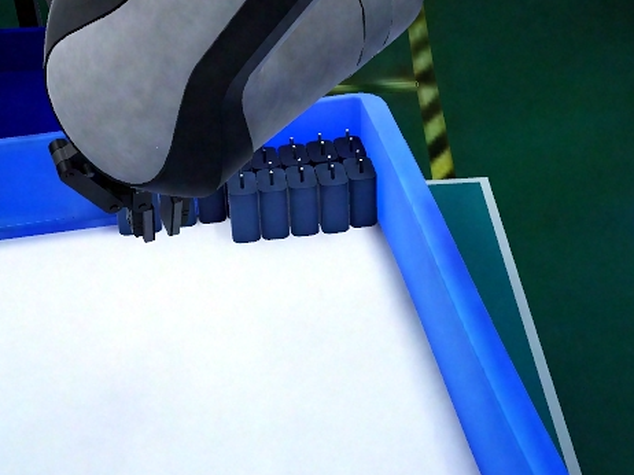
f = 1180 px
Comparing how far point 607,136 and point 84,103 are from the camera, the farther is point 607,136.
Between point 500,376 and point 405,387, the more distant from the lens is point 405,387.
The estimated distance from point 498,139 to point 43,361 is 1.883 meters.
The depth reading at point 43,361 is 0.858 meters.
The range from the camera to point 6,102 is 2.093 meters.
